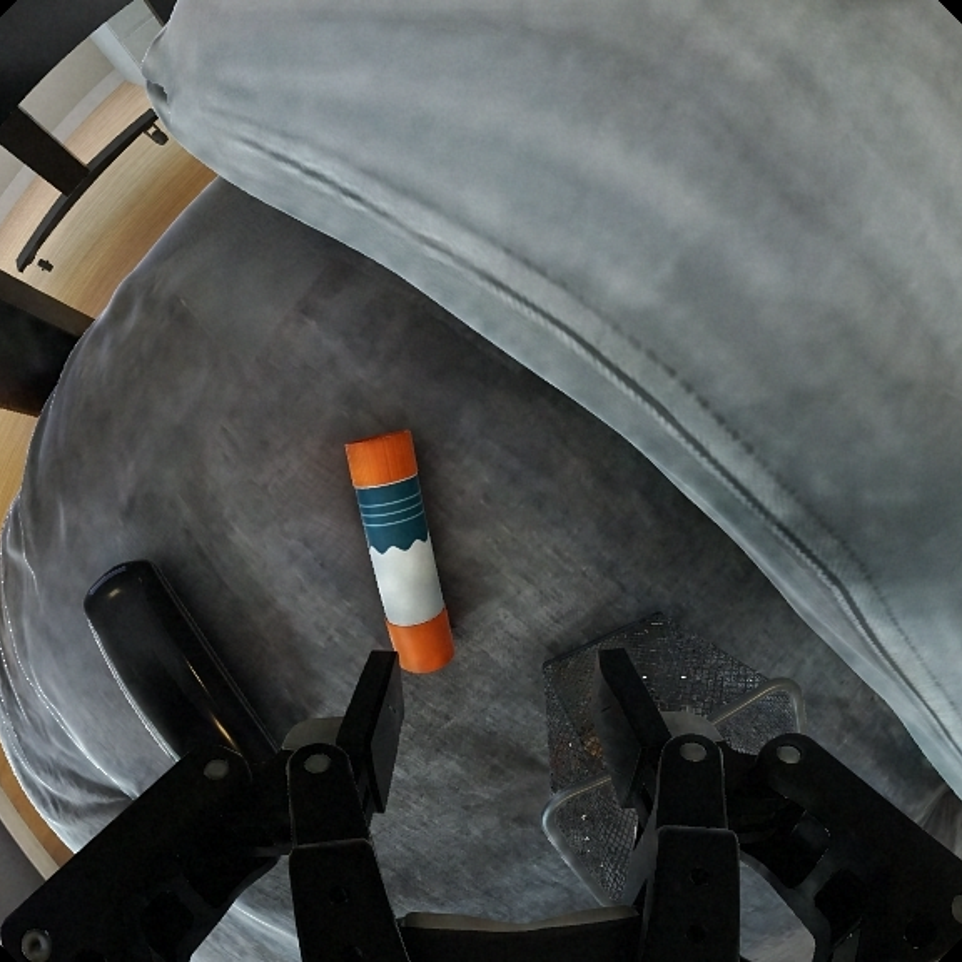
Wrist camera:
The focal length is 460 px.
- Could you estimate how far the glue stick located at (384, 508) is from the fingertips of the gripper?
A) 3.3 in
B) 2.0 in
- A
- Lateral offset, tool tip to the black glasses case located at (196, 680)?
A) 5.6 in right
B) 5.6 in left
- B
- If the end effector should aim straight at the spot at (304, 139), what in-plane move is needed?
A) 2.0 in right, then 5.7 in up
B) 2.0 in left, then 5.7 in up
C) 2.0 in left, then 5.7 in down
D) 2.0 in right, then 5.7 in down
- B
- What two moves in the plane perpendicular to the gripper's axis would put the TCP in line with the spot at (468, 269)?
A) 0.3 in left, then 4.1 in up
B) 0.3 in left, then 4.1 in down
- A
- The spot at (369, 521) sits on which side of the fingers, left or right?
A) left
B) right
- A
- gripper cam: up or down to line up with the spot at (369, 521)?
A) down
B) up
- B
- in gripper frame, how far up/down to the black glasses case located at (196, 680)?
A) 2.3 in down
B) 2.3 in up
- A
